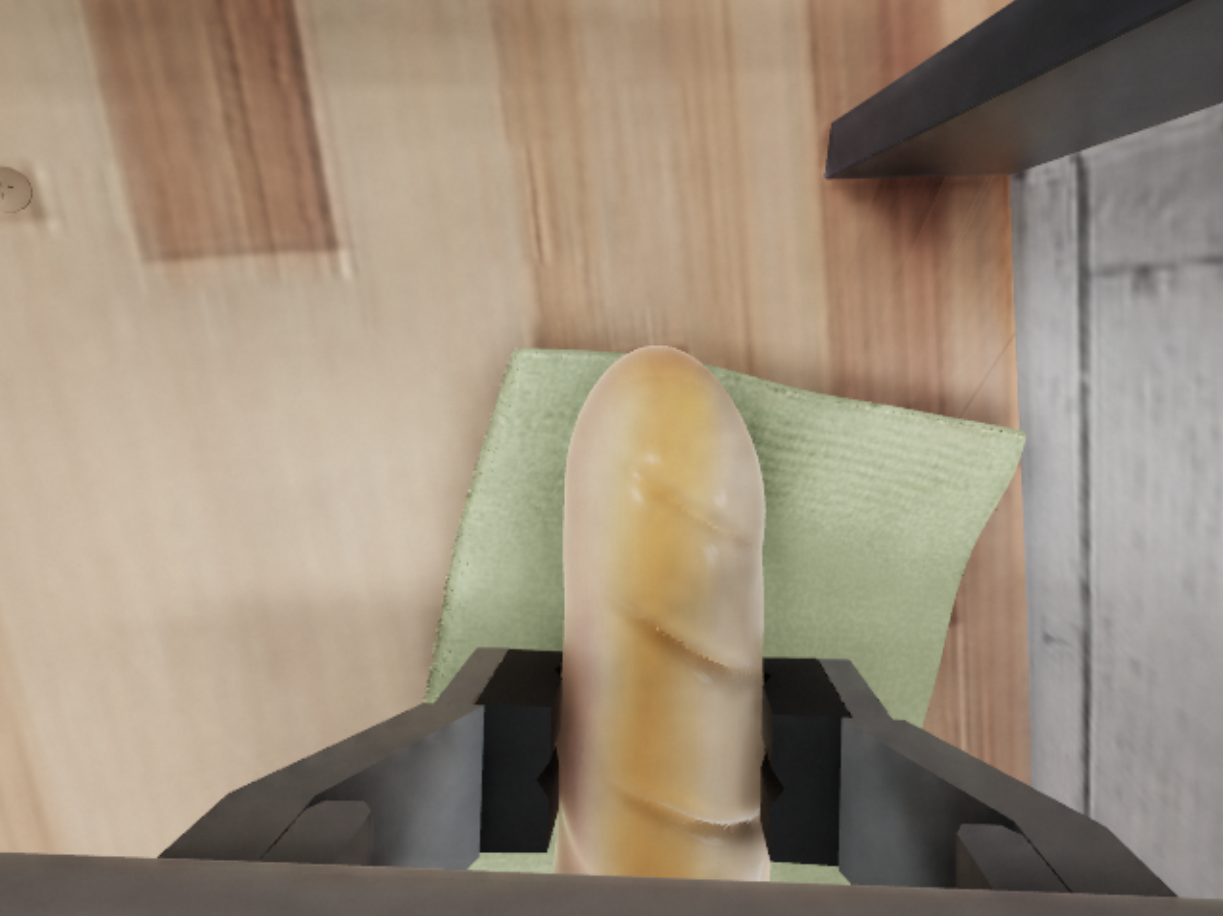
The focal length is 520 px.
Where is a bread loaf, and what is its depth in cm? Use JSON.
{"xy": [667, 703], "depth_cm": 6.1}
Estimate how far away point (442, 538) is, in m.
0.099
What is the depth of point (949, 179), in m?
0.112
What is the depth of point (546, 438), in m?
0.092
